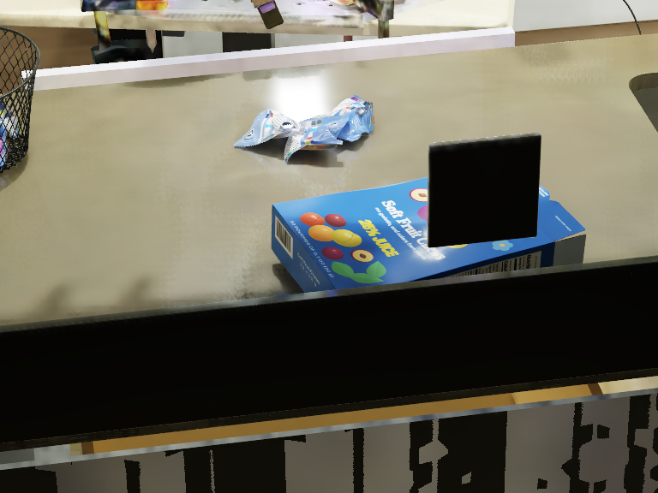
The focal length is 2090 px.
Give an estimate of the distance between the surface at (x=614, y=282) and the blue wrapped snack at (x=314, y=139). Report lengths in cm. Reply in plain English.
The distance separating the surface at (x=614, y=282) and the blue wrapped snack at (x=314, y=139) is roughly 48 centimetres.
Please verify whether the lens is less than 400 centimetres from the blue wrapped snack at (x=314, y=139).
yes
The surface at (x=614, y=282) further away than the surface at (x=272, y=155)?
no
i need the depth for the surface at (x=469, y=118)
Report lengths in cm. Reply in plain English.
The surface at (x=469, y=118) has a depth from the camera of 228 centimetres.
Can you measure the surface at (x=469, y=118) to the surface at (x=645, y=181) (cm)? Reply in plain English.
The distance from the surface at (x=469, y=118) to the surface at (x=645, y=181) is 22 centimetres.
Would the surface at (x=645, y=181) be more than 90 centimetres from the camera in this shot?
yes
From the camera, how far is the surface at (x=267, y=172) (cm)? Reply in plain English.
The surface at (x=267, y=172) has a depth from the camera of 218 centimetres.
